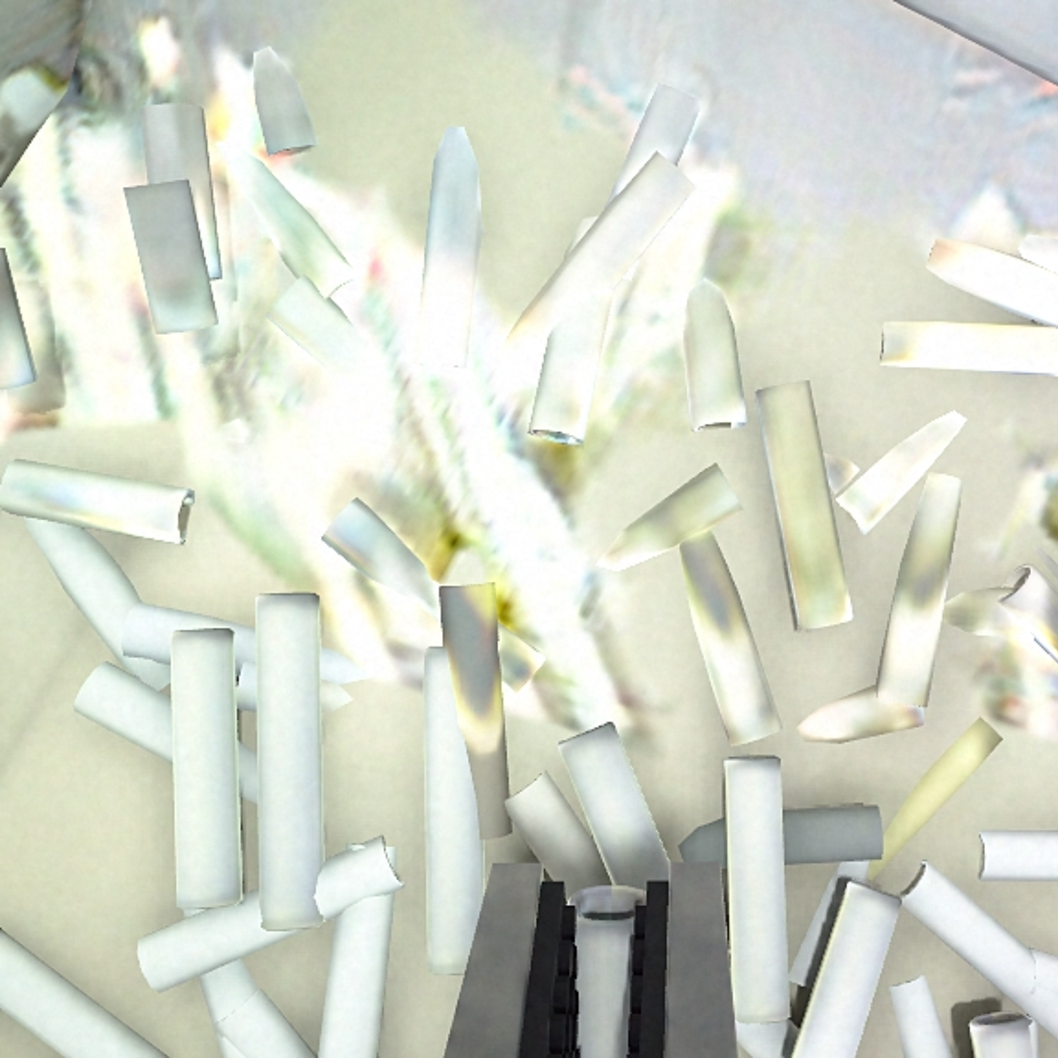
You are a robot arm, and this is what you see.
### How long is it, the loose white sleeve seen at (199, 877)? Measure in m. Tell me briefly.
0.034 meters end to end.

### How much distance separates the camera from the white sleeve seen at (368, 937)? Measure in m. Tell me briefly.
0.181 meters or so.

